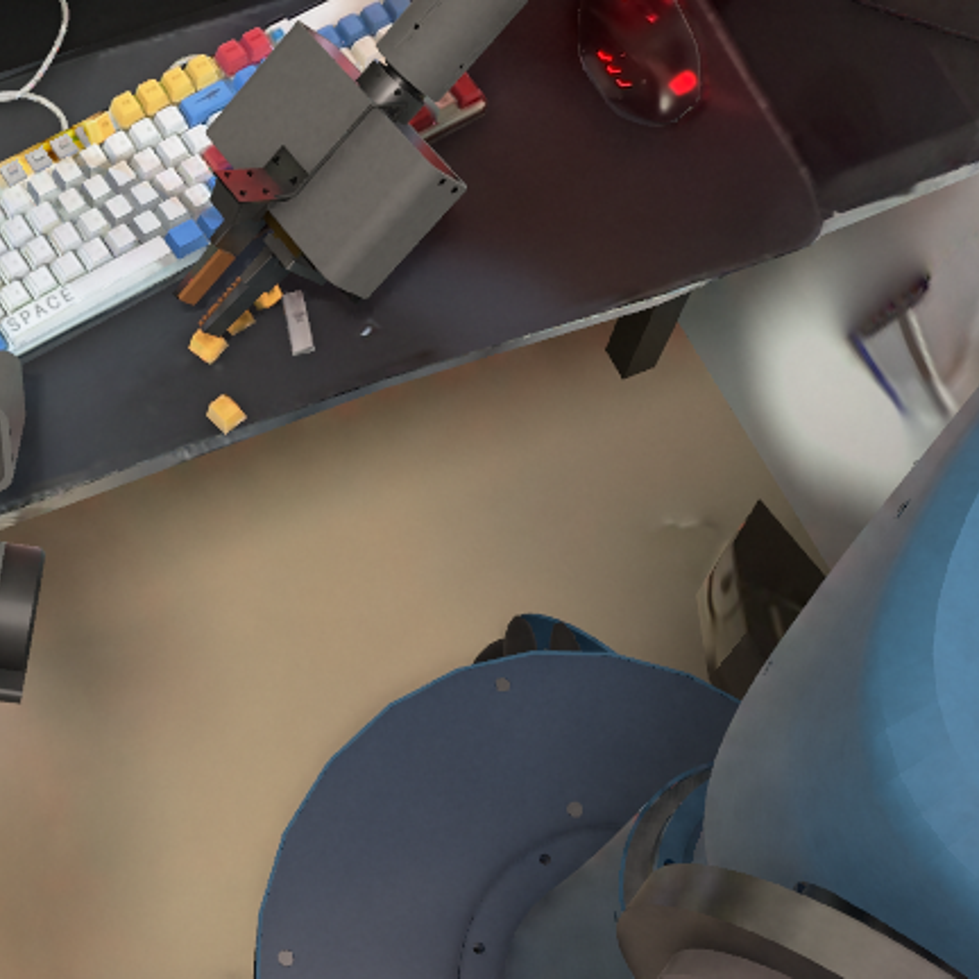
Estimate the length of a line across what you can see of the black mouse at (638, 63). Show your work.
Real span ~ 7.5 cm
Endpoints: (582, 63), (700, 63)
Span in pixels = 700 - 582 = 118 px
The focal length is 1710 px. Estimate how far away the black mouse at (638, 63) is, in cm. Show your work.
Distance from the camera = focal length * real span / span in pixels = 1710 * 7.5 / 118 = 108.7 cm
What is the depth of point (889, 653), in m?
0.442
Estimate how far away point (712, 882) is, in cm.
46.5
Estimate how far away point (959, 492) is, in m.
0.457
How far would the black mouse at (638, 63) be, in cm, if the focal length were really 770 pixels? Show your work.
Distance from the camera = focal length * real span / span in pixels = 770 * 7.5 / 118 = 48.9 cm
